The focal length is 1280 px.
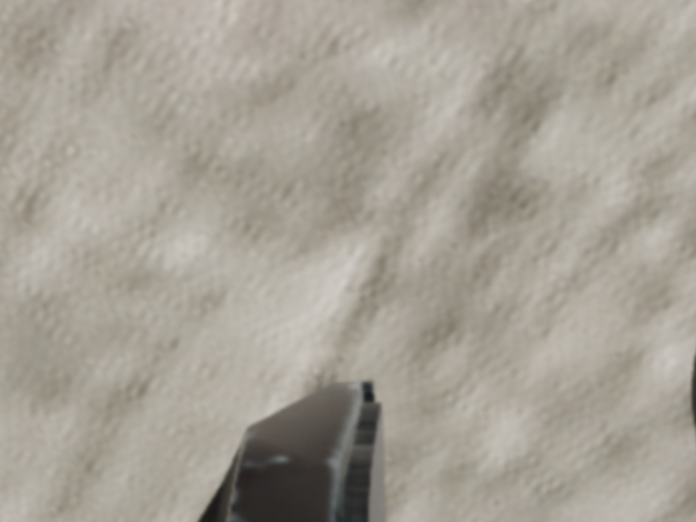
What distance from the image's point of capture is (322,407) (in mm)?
93

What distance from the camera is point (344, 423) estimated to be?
87mm

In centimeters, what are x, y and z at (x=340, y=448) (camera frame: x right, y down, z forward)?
(0.0, 1.2, 8.0)

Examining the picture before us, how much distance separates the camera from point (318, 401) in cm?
9.6

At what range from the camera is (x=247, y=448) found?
80mm

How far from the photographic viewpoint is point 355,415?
92 millimetres

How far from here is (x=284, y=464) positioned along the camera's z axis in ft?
0.249

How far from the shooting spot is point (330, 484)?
0.073m

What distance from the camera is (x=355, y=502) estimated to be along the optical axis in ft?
0.240

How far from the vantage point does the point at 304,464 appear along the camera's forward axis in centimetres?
7.6
